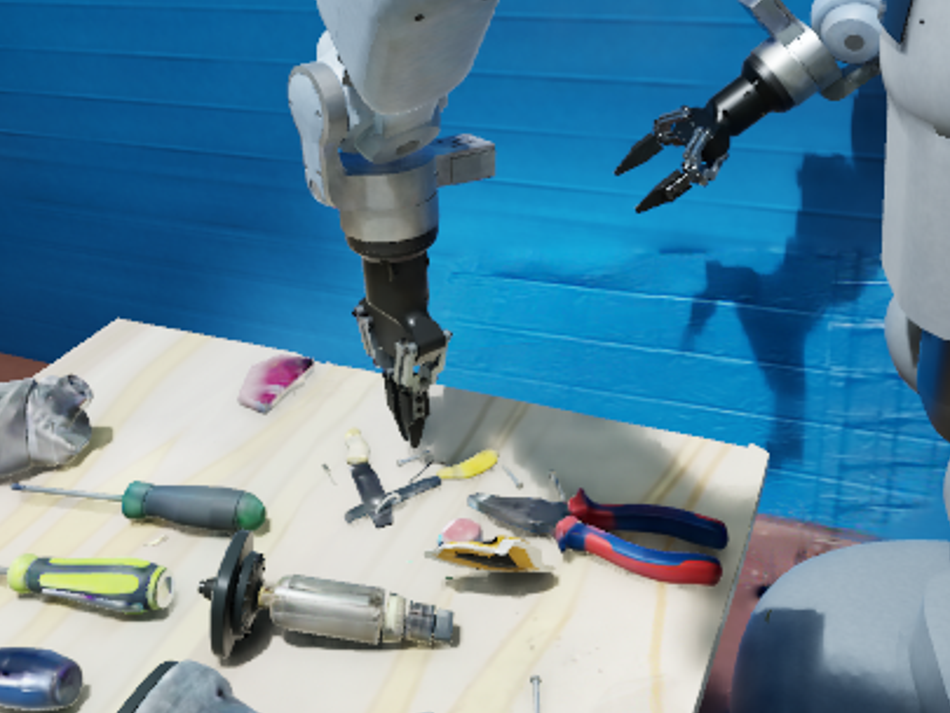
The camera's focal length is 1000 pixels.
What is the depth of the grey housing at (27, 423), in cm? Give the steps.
True size ≈ 7.3 cm
Endpoints: (21, 379), (33, 464)
Apparent size = √((33 - 21)² + (464 - 379)²) = 86 px
Distance from the camera = focal length · true size / apparent size = 1000 · 7.3 / 86 = 84.9 cm
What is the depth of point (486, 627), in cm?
66.8
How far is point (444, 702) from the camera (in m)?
0.62
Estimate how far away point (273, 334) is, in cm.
173.1
